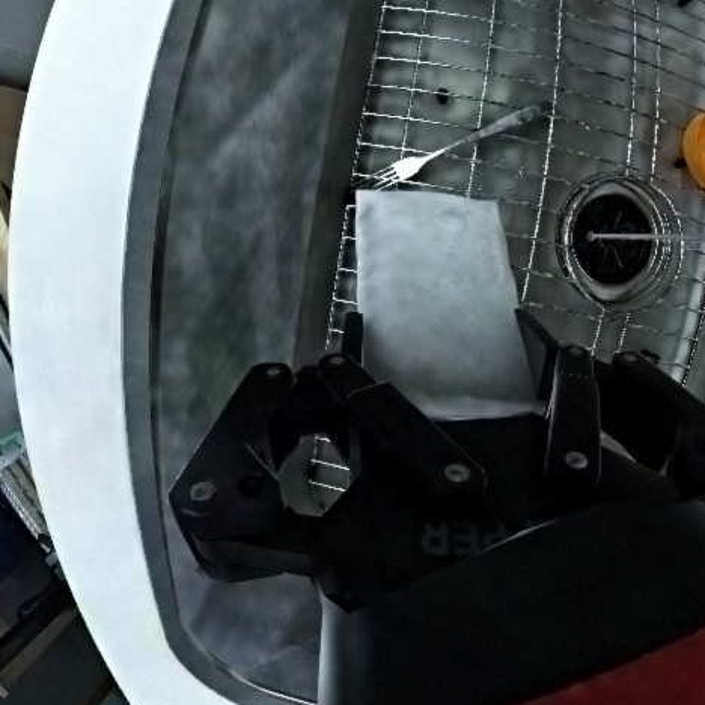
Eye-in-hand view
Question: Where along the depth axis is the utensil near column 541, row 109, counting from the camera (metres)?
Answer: ~0.271 m

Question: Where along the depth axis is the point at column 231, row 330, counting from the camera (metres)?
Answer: ~0.237 m

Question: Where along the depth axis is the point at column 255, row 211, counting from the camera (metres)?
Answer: ~0.228 m

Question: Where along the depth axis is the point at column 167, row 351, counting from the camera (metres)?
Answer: ~0.182 m

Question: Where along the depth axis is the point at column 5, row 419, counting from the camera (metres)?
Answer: ~0.384 m

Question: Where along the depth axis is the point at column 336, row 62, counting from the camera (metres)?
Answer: ~0.271 m

